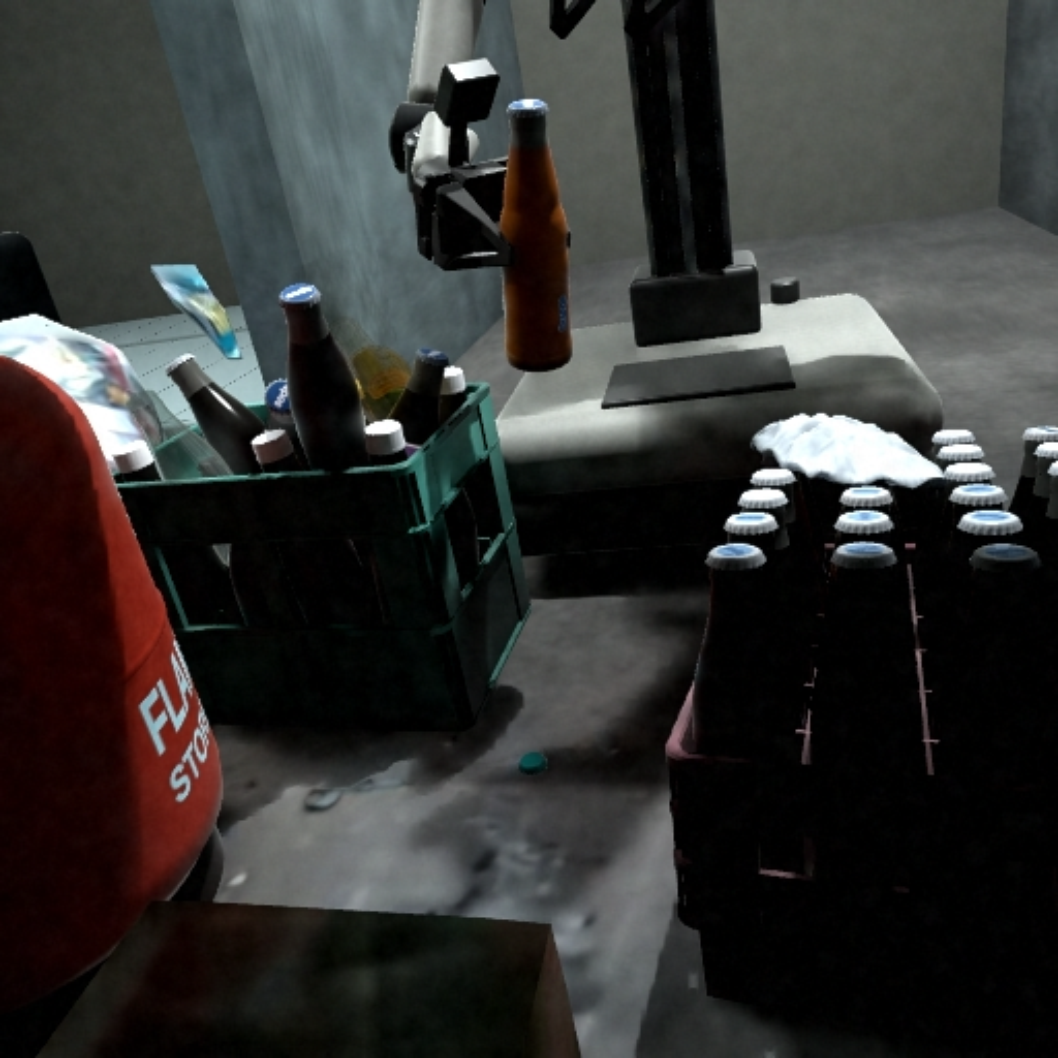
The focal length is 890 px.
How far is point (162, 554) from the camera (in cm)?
80.8
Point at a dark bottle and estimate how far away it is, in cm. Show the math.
Location: (747, 687)
Edge pixels: (744, 543), (744, 758)
Size in the image = 758 - 543 = 215 px
Physical size: about 11.1 cm
Distance = focal length * physical size / size in the image = 890 * 11.1 / 215 = 45.9 cm
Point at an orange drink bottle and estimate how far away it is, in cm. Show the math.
Location: (532, 315)
Edge pixels: (529, 117), (539, 371)
Size in the image = sqrt((539 - 529)^2 + (371 - 117)^2) = 254 px
Physical size: about 18.8 cm
Distance = focal length * physical size / size in the image = 890 * 18.8 / 254 = 65.9 cm
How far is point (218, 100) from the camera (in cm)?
134.1
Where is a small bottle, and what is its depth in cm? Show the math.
Location: (335, 443)
Edge pixels: (287, 395), (355, 381)
Size in the image = sqrt((355 - 287)^2 + (395 - 381)^2) = 69 px
Physical size: about 5.2 cm
Distance = focal length * physical size / size in the image = 890 * 5.2 / 69 = 67.1 cm
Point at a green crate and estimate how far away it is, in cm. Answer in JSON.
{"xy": [432, 689], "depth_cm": 78.7}
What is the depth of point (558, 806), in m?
0.694
